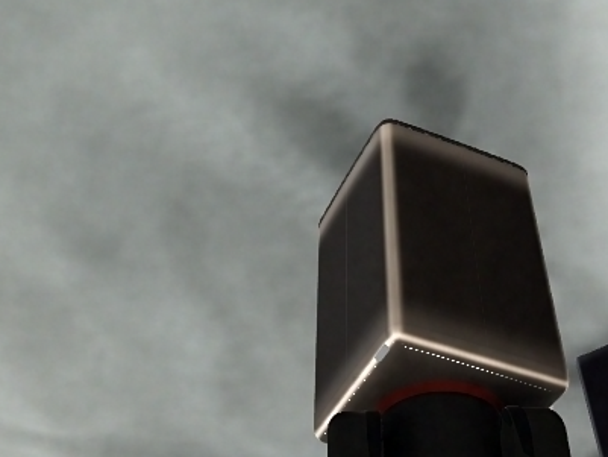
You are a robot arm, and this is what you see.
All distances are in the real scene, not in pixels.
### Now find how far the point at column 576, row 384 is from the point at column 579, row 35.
The distance is about 123 mm.

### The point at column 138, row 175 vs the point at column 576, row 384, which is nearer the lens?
Looks like the point at column 138, row 175.

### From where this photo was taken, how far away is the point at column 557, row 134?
216 mm.

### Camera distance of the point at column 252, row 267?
The camera is 249 mm from the point at column 252, row 267.

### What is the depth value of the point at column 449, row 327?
116 mm or so.

